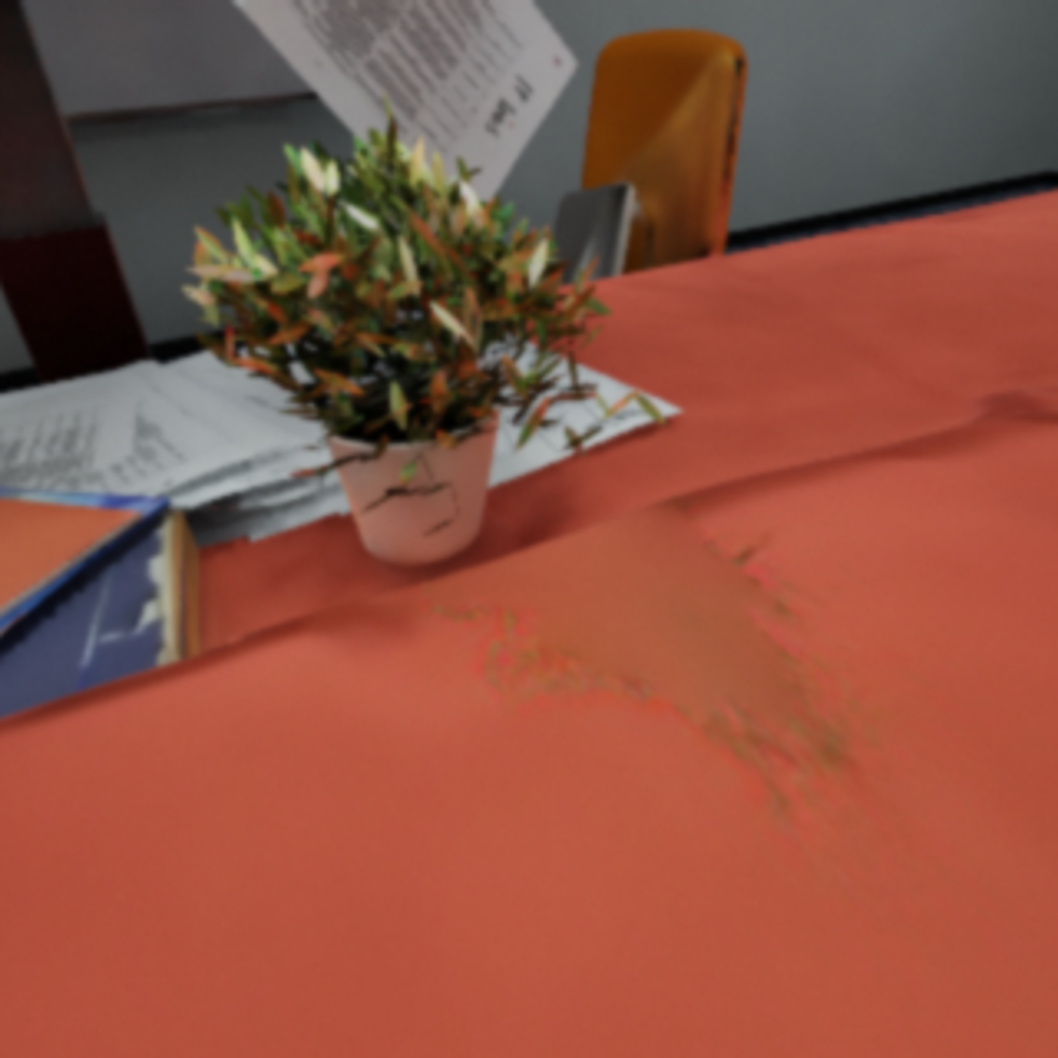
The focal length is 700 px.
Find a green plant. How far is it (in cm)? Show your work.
Pixel: (408, 514)
Edges: (292, 412), (552, 233)
Span in pixels = √((552 - 292)² + (412 - 233)²) = 316 px
Actual span ≈ 17.6 cm
Depth = focal length × actual span / span in pixels = 700 × 17.6 / 316 = 39.0 cm
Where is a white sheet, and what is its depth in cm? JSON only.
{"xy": [249, 474], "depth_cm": 53.8}
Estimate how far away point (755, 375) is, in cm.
67.1
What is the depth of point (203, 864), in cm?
23.4
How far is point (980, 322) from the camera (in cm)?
74.8
